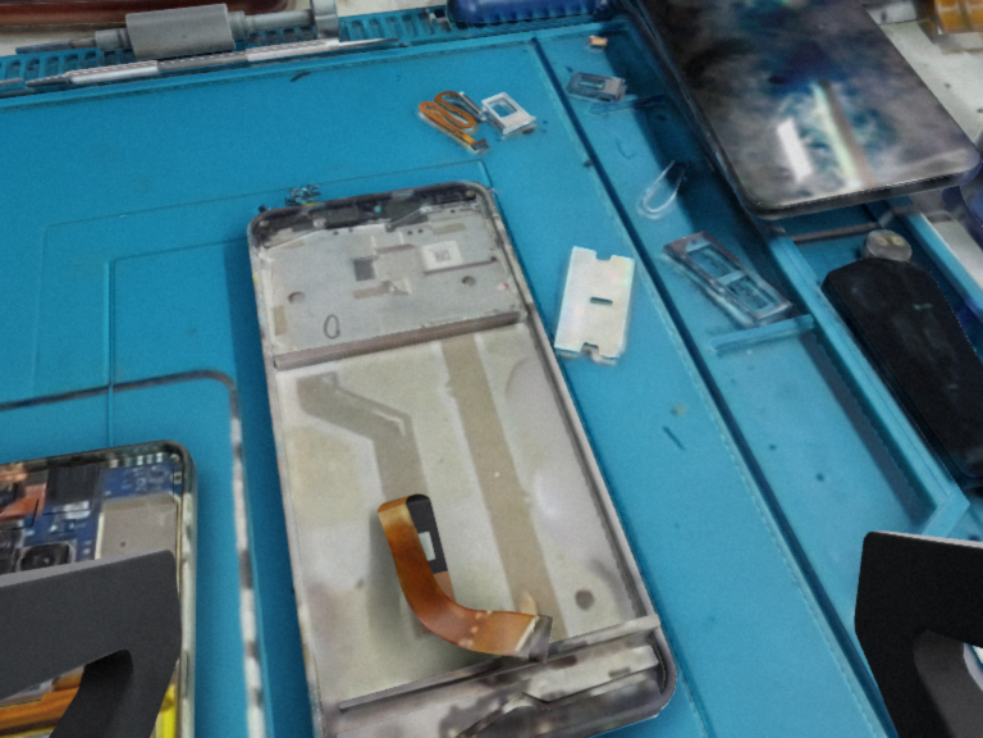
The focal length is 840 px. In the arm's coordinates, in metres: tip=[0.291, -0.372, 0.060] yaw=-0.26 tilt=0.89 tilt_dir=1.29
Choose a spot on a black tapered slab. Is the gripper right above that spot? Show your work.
Black tapered slab: at (897, 331)
Going straight down, the gripper lands at: (497, 730)
Error right in the image ≈ 0.112 m
Error up in the image ≈ 0.104 m
Image right, in the arm's axes = (cos(yaw), sin(yaw)) = (cos(-0.26), sin(-0.26)) = (0.966, -0.257)
Image up, in the arm's axes = (-sin(yaw), cos(yaw)) = (0.257, 0.966)
Move = error right × image right + error up × image up = 0.112 × (0.966, -0.257) + 0.104 × (0.257, 0.966) = (0.135, 0.072) m
Goal = tip + move = (0.291, -0.372) + (0.135, 0.072) = (0.426, -0.300) m
Distance to move = √(0.135² + 0.072²) = 0.153 m
Lined up (within 0.02 m)? 0.153 ≥ 0.02, so no
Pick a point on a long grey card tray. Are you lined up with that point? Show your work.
Long grey card tray: at (685, 246)
Going straight down, the gripper lands at: (497, 730)
Error right in the image ≈ 0.059 m
Error up in the image ≈ 0.141 m
Image right, in the arm's axes = (cos(yaw), sin(yaw)) = (cos(-0.26), sin(-0.26)) = (0.966, -0.257)
Image up, in the arm's axes = (-sin(yaw), cos(yaw)) = (0.257, 0.966)
Move = error right × image right + error up × image up = 0.059 × (0.966, -0.257) + 0.141 × (0.257, 0.966) = (0.093, 0.121) m
Goal = tip + move = (0.291, -0.372) + (0.093, 0.121) = (0.384, -0.251) m
Distance to move = √(0.093² + 0.121²) = 0.153 m
Lined up (within 0.02 m)? 0.153 ≥ 0.02, so no
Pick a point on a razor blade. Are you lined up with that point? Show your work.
Razor blade: at (600, 319)
Going straight down, the gripper lands at: (497, 730)
Error right in the image ≈ 0.031 m
Error up in the image ≈ 0.113 m
Image right, in the arm's axes = (cos(yaw), sin(yaw)) = (cos(-0.26), sin(-0.26)) = (0.966, -0.257)
Image up, in the arm's axes = (-sin(yaw), cos(yaw)) = (0.257, 0.966)
Move = error right × image right + error up × image up = 0.031 × (0.966, -0.257) + 0.113 × (0.257, 0.966) = (0.059, 0.101) m
Goal = tip + move = (0.291, -0.372) + (0.059, 0.101) = (0.350, -0.271) m
Distance to move = √(0.059² + 0.101²) = 0.117 m
Lined up (within 0.02 m)? 0.117 ≥ 0.02, so no
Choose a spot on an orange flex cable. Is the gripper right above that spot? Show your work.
Orange flex cable: at (467, 101)
Going straight down, the gripper lands at: (497, 730)
Error right in the image ≈ -0.009 m
Error up in the image ≈ 0.213 m
Image right, in the arm's axes = (cos(yaw), sin(yaw)) = (cos(-0.26), sin(-0.26)) = (0.966, -0.257)
Image up, in the arm's axes = (-sin(yaw), cos(yaw)) = (0.257, 0.966)
Move = error right × image right + error up × image up = -0.009 × (0.966, -0.257) + 0.213 × (0.257, 0.966) = (0.046, 0.208) m
Goal = tip + move = (0.291, -0.372) + (0.046, 0.208) = (0.337, -0.164) m
Distance to move = √(0.046² + 0.208²) = 0.213 m
Lined up (within 0.02 m)? 0.213 ≥ 0.02, so no
